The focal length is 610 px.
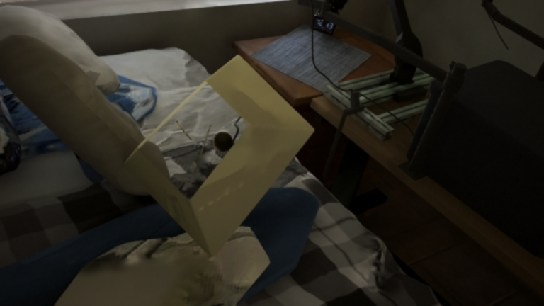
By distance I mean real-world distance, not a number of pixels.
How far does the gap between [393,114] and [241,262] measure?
81.6 cm

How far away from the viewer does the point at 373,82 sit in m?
2.077

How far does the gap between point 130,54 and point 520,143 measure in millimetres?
1281

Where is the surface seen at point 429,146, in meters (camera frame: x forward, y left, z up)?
(1.692, -0.436, 0.017)

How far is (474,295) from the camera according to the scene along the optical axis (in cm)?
246.9

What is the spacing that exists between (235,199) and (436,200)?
66.1 cm

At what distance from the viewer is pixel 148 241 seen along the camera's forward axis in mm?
1366

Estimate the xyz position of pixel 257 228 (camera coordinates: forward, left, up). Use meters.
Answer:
(1.476, 0.035, -0.182)

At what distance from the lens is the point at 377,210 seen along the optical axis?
277.0 centimetres

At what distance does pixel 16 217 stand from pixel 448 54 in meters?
1.950

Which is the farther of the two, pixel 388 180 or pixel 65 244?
pixel 388 180

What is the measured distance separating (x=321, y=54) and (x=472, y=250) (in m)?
1.095

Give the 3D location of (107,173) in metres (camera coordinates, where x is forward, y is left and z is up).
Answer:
(1.427, 0.385, -0.047)

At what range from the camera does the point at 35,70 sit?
1253 millimetres

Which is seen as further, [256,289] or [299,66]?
[299,66]

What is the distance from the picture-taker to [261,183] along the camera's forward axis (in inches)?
52.24

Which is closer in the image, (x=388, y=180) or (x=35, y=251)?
(x=35, y=251)

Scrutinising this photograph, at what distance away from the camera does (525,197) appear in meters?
1.531

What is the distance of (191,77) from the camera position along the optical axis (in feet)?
6.732

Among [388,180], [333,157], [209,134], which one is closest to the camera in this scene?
[209,134]

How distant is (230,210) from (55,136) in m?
0.620

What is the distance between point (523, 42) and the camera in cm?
237.1

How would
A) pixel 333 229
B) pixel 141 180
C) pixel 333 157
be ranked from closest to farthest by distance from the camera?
pixel 141 180 → pixel 333 229 → pixel 333 157
